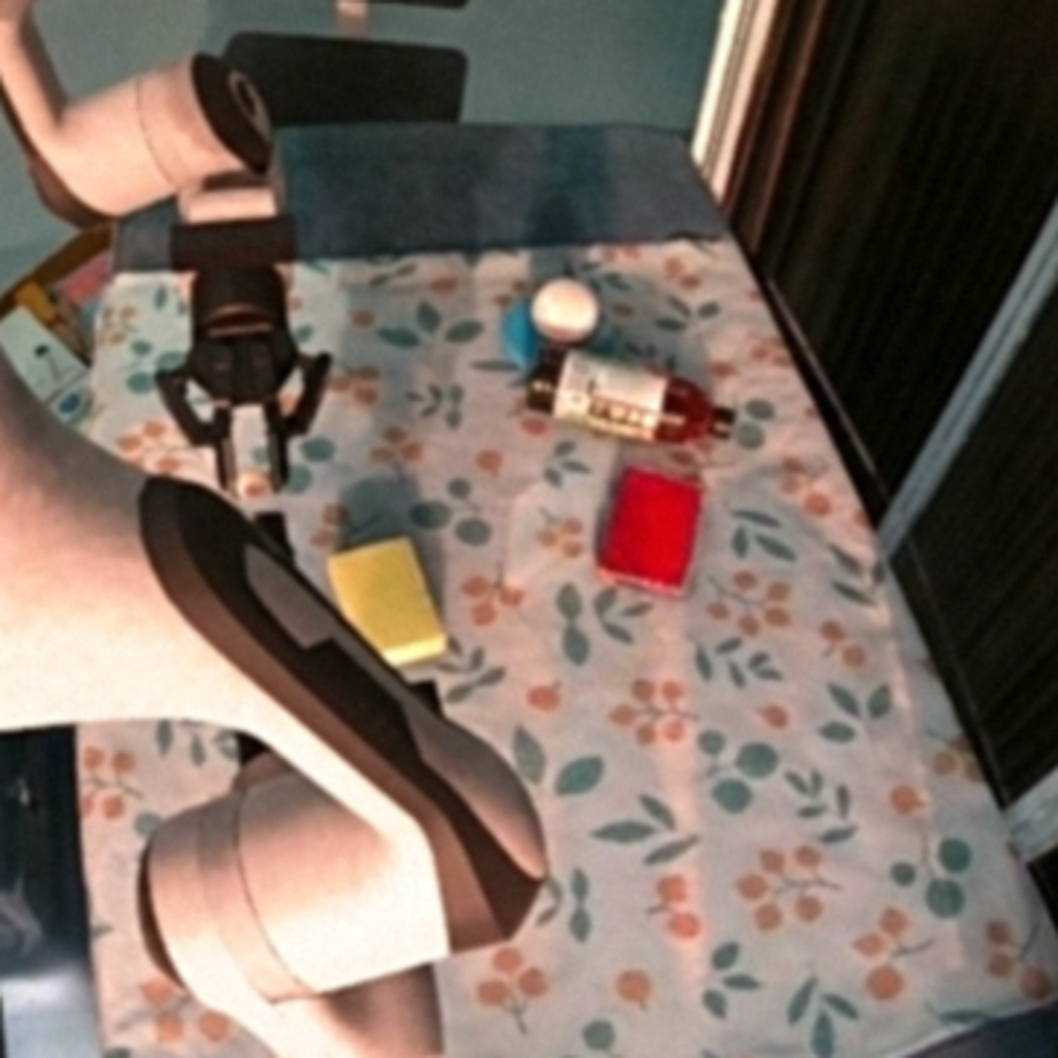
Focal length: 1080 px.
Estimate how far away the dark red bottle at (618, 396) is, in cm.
98.9
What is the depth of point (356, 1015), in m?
0.423
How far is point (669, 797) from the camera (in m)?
0.788
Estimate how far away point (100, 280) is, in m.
1.481
